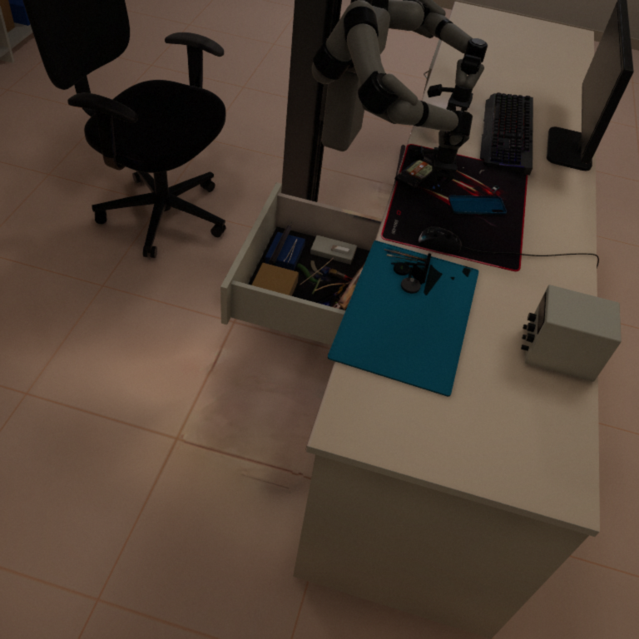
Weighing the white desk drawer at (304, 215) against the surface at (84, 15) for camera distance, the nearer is the white desk drawer at (304, 215).
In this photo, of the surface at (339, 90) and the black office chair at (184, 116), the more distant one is the black office chair at (184, 116).
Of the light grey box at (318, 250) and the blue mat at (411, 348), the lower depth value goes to the blue mat.
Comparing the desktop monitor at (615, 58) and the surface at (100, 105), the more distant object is the surface at (100, 105).
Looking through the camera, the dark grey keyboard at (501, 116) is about 2.33 metres away.
